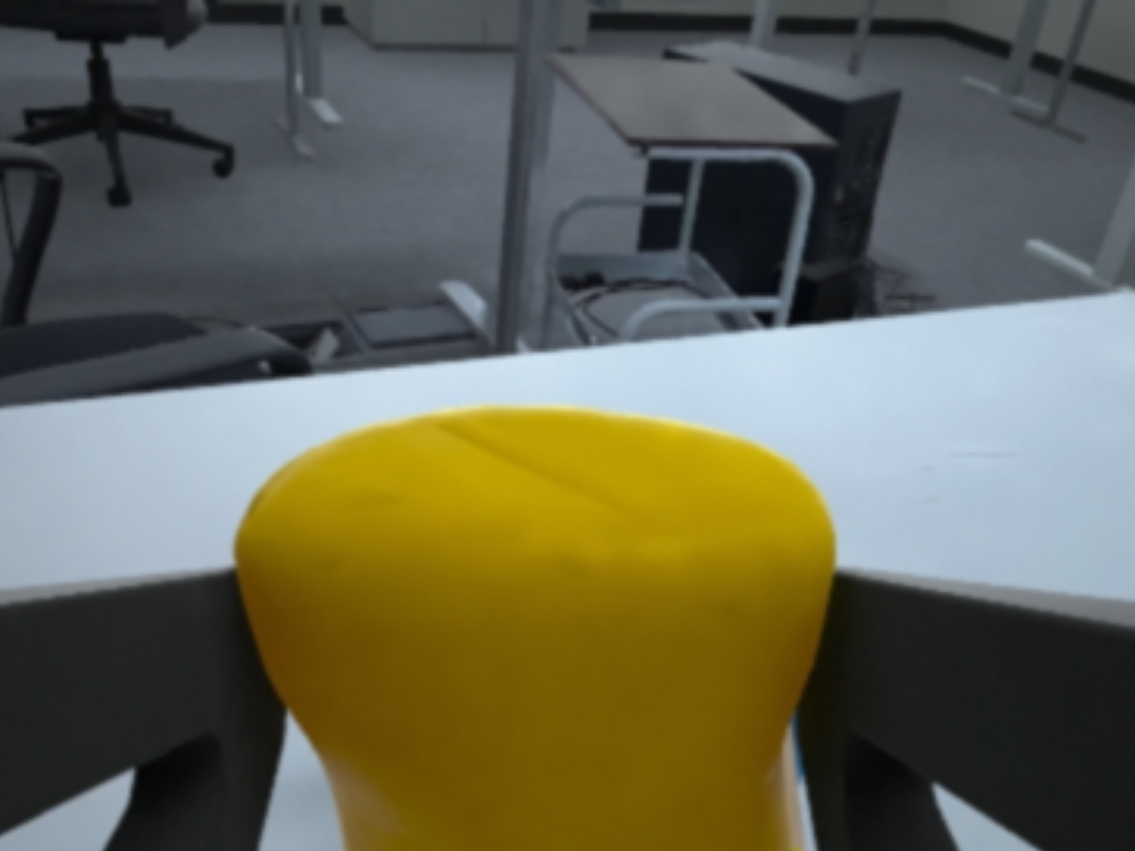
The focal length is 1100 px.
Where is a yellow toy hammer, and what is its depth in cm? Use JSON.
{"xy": [472, 643], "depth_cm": 6.6}
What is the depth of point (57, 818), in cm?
30.1
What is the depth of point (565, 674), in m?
0.07
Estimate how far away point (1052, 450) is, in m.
0.54
